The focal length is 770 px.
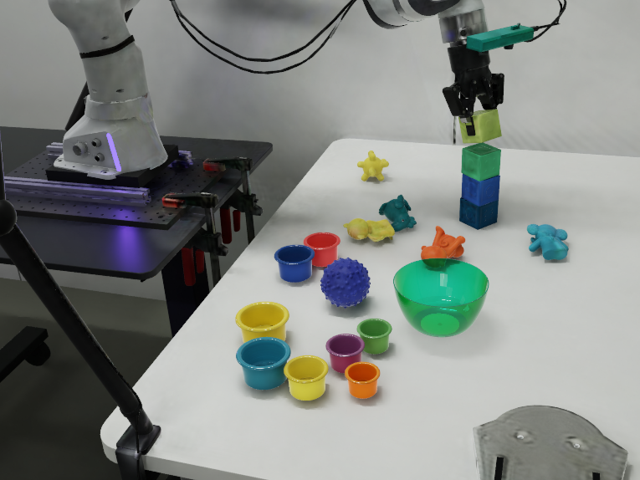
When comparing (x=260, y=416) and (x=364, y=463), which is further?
(x=260, y=416)

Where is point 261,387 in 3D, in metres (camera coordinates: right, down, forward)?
(-0.086, 0.217, 1.127)

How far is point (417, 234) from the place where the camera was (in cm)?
154.5

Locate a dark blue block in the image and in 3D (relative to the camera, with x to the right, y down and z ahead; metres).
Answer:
(473, 211), at (0.308, -0.058, 1.543)

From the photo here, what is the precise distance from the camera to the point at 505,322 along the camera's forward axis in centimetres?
125.8

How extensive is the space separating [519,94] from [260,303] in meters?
0.955

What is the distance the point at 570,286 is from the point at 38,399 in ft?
4.839

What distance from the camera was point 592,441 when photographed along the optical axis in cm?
98.0

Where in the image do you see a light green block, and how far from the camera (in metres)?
(483,129), 1.458 metres

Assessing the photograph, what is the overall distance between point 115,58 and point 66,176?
0.858 ft

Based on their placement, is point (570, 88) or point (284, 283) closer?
point (284, 283)

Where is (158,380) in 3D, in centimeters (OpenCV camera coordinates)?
(-24.5, 21.4, 116.5)

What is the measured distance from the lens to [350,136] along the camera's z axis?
205.0cm

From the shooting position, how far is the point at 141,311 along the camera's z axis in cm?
247.8

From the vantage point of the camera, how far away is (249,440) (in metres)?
1.041

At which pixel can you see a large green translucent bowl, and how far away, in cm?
[433, 312], 116.3 cm

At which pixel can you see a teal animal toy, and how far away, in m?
(401, 215), 1.552 m

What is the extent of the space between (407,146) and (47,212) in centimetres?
92.9

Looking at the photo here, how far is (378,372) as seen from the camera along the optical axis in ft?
3.616

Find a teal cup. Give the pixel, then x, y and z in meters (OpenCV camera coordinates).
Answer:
(269, 364), at (-0.077, 0.191, 1.179)

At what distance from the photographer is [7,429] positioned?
2003 mm

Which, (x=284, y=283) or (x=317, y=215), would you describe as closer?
(x=284, y=283)
